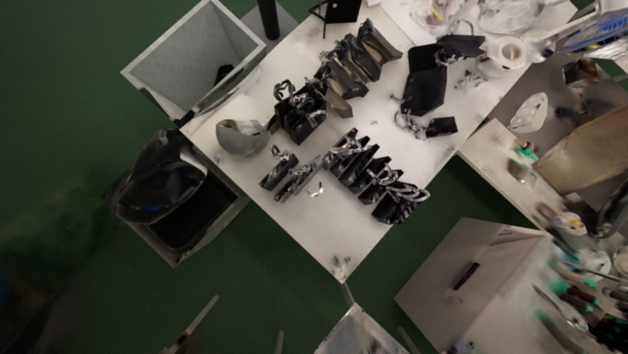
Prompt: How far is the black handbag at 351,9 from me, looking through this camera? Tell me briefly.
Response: About 111.2 cm.

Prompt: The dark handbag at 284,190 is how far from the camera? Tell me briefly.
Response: Roughly 92.9 cm from the viewpoint.

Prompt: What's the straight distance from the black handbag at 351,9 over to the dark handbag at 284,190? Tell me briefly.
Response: 111.6 cm or so.

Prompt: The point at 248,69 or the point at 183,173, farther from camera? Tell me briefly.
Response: I'd go with the point at 248,69.

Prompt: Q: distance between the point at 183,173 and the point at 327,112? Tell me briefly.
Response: My estimate is 83.4 cm.

